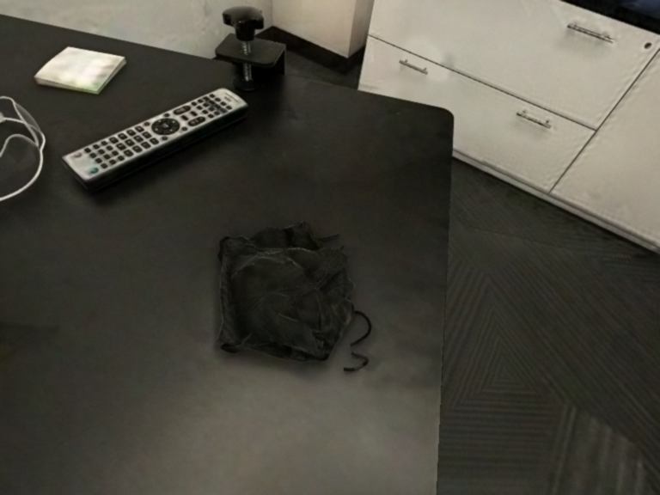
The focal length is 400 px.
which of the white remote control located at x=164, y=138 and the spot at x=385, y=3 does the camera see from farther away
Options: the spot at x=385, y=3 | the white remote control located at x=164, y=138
the spot at x=385, y=3
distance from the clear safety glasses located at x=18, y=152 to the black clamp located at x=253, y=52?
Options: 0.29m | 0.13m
0.29m
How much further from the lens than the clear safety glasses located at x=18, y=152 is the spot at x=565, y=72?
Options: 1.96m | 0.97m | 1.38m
0.97m
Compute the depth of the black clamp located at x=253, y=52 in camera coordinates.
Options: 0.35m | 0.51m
0.51m
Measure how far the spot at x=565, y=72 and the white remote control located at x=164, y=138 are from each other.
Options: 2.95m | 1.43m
1.43m
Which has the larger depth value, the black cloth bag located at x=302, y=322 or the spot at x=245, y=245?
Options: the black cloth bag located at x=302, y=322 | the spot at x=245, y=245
the spot at x=245, y=245
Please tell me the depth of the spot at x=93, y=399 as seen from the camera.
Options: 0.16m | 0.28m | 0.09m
0.28m
